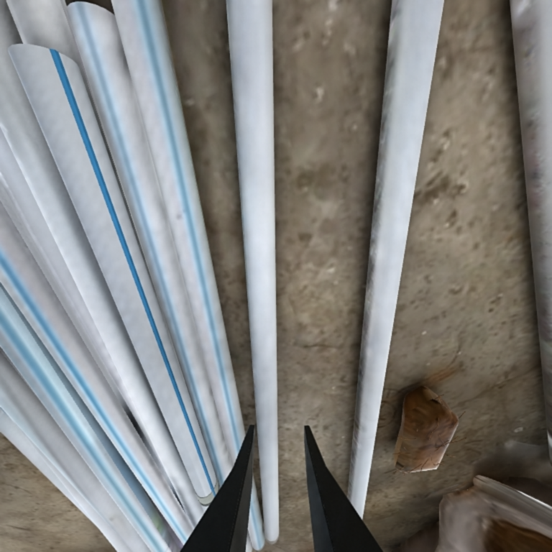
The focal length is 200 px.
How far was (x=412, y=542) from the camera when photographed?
24.2 cm

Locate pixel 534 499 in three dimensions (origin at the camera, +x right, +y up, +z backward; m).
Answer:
(0.199, -0.172, -0.156)

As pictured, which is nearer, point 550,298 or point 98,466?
point 550,298

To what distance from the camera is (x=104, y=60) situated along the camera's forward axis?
0.073 meters

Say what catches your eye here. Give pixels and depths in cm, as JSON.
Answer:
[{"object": "brown chunk", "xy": [420, 414], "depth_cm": 14.2}, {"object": "long white pipe", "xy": [128, 274], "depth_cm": 9.0}, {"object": "stacked pipe", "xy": [87, 372], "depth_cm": 11.8}]

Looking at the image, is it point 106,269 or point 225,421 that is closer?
point 106,269

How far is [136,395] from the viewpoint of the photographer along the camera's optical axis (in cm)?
12.5

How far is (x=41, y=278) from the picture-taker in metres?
0.098

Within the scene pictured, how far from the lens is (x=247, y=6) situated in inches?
2.67

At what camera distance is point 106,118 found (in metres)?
0.079

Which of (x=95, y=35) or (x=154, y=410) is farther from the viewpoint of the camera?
(x=154, y=410)

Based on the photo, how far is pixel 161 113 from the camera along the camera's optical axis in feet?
0.259

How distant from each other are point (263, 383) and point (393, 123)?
153 millimetres

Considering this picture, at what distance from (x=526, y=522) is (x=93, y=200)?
39.4 cm

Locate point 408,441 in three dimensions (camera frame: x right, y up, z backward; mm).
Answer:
(102, -127, -155)

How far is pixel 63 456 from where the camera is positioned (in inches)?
5.45

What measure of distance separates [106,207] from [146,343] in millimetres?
66

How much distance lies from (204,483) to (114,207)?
0.199m
